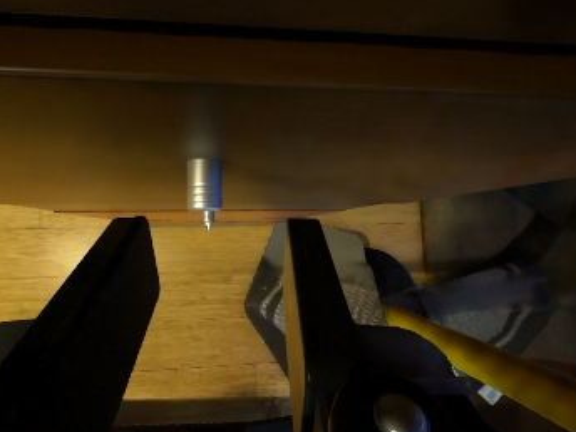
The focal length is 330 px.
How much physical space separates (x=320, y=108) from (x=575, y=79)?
4.6 centimetres

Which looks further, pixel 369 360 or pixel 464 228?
pixel 464 228

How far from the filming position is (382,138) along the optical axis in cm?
8.8

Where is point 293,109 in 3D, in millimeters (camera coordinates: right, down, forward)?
(1, -21, 65)

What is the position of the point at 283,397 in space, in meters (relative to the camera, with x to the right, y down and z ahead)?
(-0.019, 0.538, 1.010)

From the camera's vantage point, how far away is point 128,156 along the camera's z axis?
97 millimetres

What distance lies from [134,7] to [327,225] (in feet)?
3.41

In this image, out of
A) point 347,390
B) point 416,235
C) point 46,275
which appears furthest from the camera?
point 416,235

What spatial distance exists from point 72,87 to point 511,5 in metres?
0.06

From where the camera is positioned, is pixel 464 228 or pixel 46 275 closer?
pixel 46 275

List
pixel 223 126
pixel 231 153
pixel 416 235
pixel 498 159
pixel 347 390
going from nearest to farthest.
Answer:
1. pixel 347 390
2. pixel 223 126
3. pixel 231 153
4. pixel 498 159
5. pixel 416 235

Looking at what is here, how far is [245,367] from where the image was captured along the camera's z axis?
98.9 centimetres

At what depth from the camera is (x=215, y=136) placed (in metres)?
0.08

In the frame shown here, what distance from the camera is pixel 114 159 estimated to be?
0.10m

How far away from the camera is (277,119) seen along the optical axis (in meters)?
0.07

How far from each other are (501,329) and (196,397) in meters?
0.93

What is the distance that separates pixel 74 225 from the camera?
89.8 cm

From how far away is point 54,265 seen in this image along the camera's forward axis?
34.68 inches

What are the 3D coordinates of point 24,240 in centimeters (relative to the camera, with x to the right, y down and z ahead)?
(-74.2, 6.7, 86.6)

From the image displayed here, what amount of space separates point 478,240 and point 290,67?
4.196 ft

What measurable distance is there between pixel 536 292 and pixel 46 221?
4.861ft

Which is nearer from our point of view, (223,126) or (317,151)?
(223,126)

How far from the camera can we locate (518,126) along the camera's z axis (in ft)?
0.27
